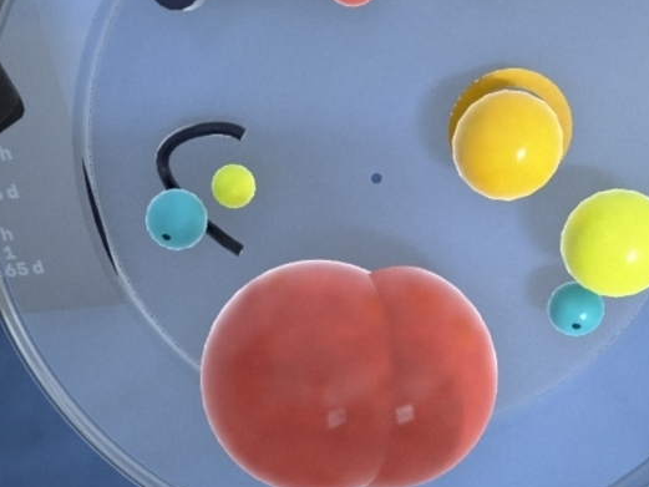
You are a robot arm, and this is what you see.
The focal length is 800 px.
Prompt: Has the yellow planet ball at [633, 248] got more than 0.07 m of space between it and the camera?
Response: yes

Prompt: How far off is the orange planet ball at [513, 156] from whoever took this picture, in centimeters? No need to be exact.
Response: around 13 cm

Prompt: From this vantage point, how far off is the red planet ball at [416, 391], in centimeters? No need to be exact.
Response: around 12 cm

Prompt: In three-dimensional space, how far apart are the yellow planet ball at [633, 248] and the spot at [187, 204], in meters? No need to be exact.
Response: around 0.08 m

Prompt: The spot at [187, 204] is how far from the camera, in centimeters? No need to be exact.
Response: around 14 cm

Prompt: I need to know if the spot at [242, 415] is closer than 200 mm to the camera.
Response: yes

